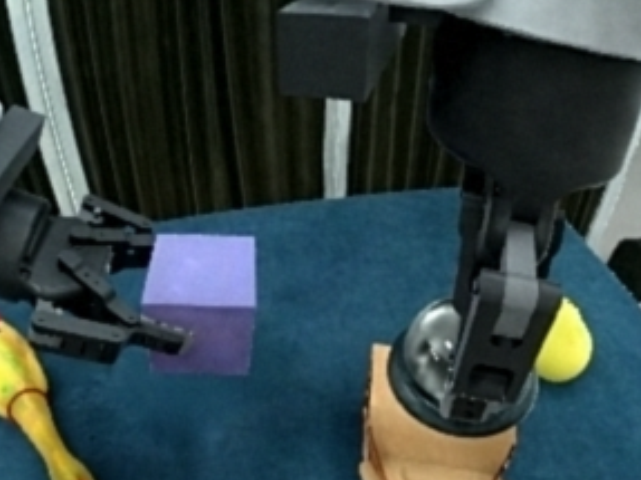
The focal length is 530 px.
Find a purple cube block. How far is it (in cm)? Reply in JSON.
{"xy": [202, 302], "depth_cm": 31.7}
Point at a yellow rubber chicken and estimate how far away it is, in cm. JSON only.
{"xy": [18, 373], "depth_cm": 45.4}
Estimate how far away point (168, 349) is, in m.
0.329
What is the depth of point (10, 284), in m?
0.279
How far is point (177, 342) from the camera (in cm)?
32.4
